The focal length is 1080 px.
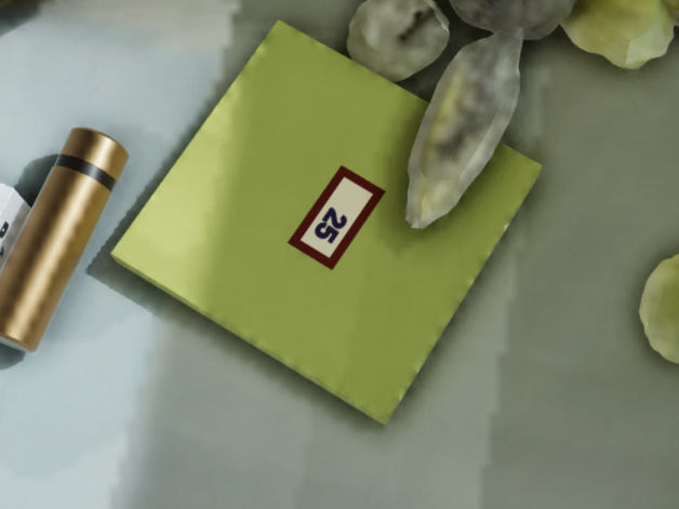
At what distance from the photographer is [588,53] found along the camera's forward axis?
270mm

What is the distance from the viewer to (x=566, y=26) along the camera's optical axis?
0.865ft

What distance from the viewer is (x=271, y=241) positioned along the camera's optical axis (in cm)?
25.0

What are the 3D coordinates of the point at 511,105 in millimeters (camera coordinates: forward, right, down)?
(246, 39, -34)

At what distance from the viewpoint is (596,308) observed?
0.250 meters

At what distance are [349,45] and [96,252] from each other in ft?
0.258

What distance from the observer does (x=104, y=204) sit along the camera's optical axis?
0.253 metres

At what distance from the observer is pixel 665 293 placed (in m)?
0.243

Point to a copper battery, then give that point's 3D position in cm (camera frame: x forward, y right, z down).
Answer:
[95, 175], at (25.0, -5.6, -1.8)

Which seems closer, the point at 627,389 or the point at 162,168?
the point at 627,389

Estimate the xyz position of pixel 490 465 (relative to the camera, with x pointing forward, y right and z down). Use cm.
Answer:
(23.9, 3.4, 4.7)

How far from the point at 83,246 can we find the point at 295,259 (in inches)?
1.92

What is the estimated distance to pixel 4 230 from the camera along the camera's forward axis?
251 mm

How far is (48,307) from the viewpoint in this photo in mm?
243

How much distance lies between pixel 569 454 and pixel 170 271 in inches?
3.92

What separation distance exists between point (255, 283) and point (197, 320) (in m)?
0.017

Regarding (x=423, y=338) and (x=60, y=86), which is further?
(x=60, y=86)
